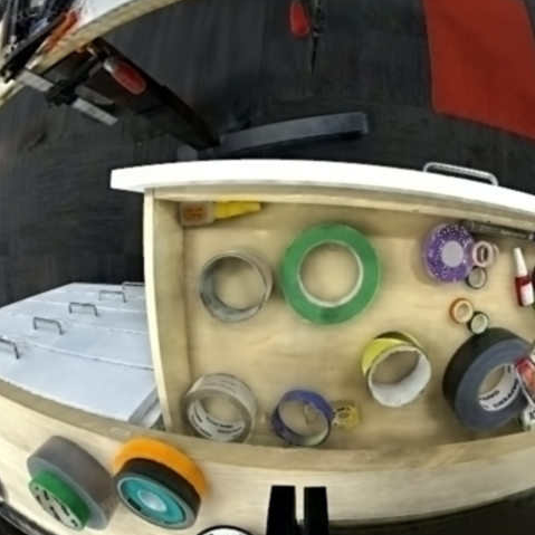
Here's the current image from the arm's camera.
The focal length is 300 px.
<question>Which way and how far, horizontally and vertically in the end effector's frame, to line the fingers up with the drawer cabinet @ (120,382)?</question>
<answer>left by 0.276 metres / down by 0.139 metres</answer>
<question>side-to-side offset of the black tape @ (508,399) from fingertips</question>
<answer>right by 0.312 metres</answer>
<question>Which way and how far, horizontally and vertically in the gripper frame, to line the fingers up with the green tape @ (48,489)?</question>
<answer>left by 0.297 metres / down by 0.188 metres</answer>
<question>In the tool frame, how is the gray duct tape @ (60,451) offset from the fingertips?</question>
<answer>left by 0.296 metres / down by 0.164 metres / forward by 0.133 metres</answer>
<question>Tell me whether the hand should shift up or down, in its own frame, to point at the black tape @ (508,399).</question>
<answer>down</answer>
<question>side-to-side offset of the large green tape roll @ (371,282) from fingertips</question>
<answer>right by 0.081 metres</answer>
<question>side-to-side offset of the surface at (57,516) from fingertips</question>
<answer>left by 0.332 metres</answer>
